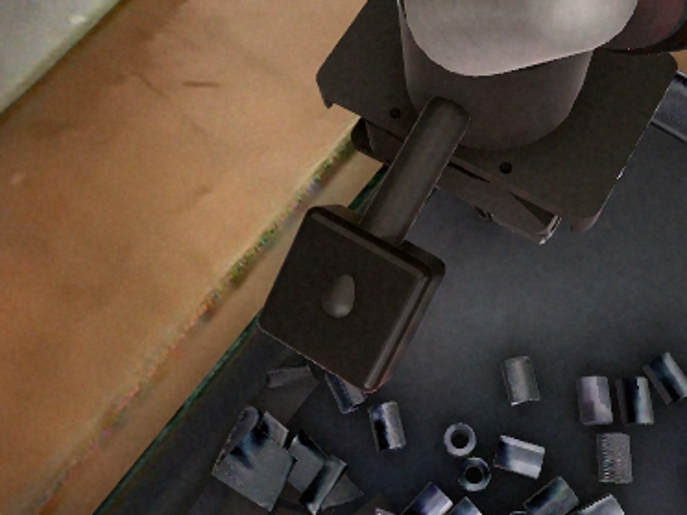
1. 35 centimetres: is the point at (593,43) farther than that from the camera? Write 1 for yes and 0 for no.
0
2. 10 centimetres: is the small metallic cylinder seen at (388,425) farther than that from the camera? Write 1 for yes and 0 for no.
1
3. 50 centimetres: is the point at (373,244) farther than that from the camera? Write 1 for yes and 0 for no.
0
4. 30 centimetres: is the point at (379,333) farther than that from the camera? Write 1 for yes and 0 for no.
0
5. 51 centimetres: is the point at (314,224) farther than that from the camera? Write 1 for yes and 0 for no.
0
